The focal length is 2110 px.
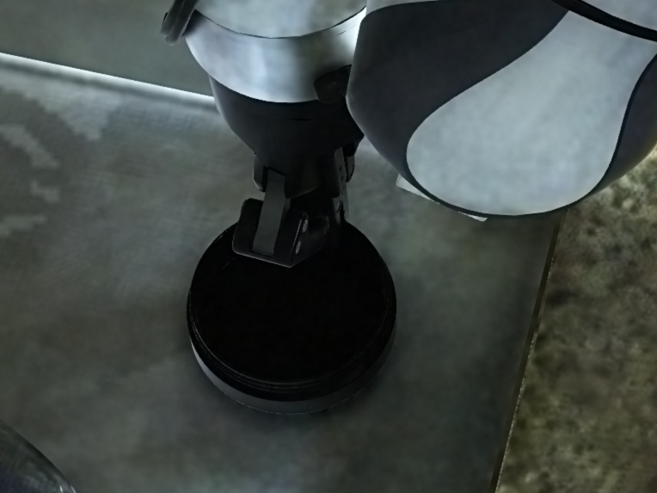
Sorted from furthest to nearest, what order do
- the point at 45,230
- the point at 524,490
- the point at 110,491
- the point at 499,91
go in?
the point at 45,230 → the point at 110,491 → the point at 524,490 → the point at 499,91

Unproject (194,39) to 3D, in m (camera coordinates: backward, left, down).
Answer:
(-0.801, 0.051, -0.079)

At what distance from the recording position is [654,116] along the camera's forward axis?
663 mm

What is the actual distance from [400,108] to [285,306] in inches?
12.98

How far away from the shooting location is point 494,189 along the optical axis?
0.68 m

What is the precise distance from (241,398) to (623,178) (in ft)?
0.70

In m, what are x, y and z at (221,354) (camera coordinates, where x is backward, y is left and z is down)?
(-0.971, 0.049, 0.050)

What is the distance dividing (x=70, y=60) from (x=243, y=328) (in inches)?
7.45

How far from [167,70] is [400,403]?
0.22 meters

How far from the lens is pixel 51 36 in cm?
106.5

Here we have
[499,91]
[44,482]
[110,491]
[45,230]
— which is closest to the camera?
[499,91]

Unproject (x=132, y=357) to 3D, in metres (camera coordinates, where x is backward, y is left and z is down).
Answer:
(-0.981, 0.091, 0.052)

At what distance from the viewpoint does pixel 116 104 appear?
107.3cm

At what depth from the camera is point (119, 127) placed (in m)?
1.06

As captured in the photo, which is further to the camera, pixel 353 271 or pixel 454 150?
pixel 353 271

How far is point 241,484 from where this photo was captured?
36.88 inches

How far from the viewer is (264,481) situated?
3.077ft

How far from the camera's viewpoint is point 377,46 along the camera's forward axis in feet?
2.18

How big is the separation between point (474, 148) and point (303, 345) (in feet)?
1.07

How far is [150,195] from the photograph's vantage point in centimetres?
103.8

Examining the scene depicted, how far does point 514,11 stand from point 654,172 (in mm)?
240

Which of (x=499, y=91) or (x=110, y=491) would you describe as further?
(x=110, y=491)

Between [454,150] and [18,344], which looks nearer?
[454,150]
